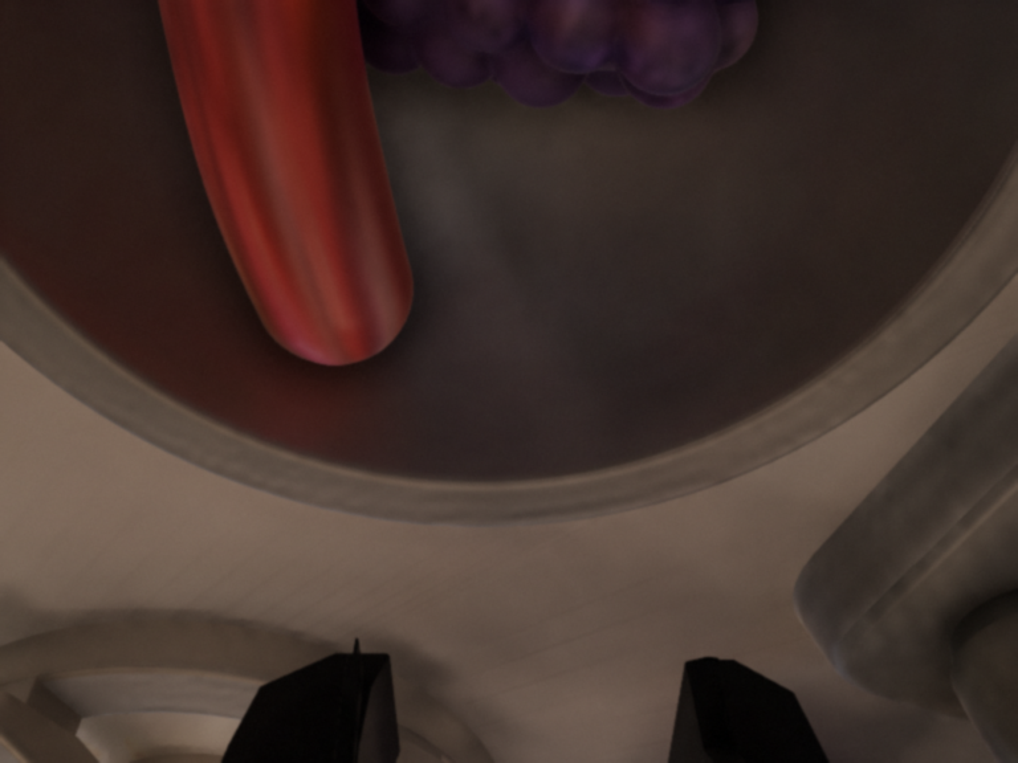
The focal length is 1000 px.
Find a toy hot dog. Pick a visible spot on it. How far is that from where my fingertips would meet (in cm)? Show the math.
Where the fingertips would meet: at (530, 702), depth: about 12.5 cm
Toy hot dog: at (322, 220), depth: about 14.2 cm
Ahead = object depth - fingertip depth = 14.2 - 12.5 = 1.7 cm
Right of the fingertips: about -2.9 cm
Down from the fingertips: about -6.3 cm
Distance = sqrt(ahead^2 + right^2 + down^2) = sqrt(1.7^2 + (-2.9)^2 + (-6.3)^2) = 7.1 cm
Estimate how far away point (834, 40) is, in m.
0.15
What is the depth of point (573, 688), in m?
0.20
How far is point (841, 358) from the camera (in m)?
0.15
